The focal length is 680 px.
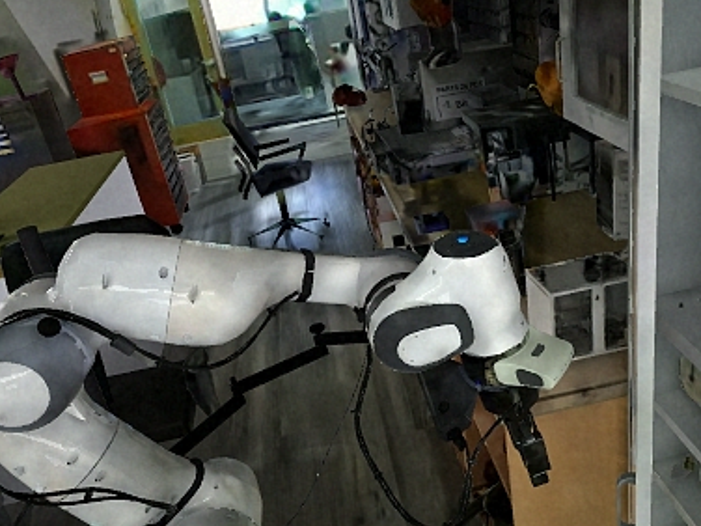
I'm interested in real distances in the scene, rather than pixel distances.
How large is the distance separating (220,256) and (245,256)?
0.034 m

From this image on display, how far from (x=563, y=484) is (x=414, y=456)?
48.54 inches

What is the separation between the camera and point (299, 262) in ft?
2.638

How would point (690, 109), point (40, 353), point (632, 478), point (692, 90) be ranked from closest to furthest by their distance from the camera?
point (40, 353) < point (632, 478) < point (692, 90) < point (690, 109)

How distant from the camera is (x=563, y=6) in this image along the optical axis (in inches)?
68.48

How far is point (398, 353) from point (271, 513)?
84.07 inches

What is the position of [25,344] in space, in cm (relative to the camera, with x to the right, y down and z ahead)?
(-29.1, 7.4, 63.0)

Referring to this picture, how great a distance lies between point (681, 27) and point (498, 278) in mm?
758

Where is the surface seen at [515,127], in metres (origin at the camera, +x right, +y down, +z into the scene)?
(0.551, -0.447, 2.274)

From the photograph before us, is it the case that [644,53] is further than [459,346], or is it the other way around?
[459,346]

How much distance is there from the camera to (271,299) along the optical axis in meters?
0.790

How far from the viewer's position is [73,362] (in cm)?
65.2

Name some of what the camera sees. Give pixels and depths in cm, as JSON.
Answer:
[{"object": "cabinet door", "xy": [638, 459], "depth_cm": 86.7}]

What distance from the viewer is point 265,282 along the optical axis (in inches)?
29.44

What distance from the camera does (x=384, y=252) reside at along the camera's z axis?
84.2cm

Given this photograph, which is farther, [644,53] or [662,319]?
[662,319]

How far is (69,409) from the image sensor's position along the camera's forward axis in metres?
0.736

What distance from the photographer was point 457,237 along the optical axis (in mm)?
750
